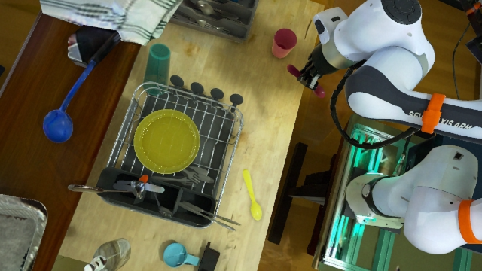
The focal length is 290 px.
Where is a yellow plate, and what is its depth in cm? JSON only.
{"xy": [175, 130], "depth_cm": 86.3}
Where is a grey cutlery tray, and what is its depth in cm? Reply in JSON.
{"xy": [243, 13], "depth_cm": 102.6}
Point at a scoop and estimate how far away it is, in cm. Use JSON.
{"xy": [174, 253], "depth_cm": 87.2}
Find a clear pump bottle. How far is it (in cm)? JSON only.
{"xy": [116, 258], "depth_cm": 70.1}
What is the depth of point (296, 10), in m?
1.075
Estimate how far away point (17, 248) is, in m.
0.692
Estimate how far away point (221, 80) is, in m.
0.993
